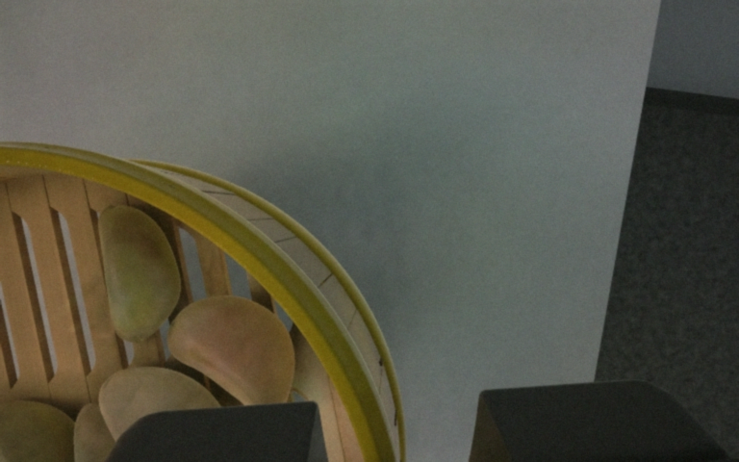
Between point (253, 400) and point (564, 63), the one that comes first in depth is point (253, 400).
Looking through the camera, point (400, 122) is about 25.8 centimetres away.
The depth of point (465, 164) is 25.9 centimetres.
Measured point to point, point (329, 33) and point (400, 122) are 6.3 centimetres apart.
The estimated depth of point (618, 87) from the camera is 25.3 centimetres.
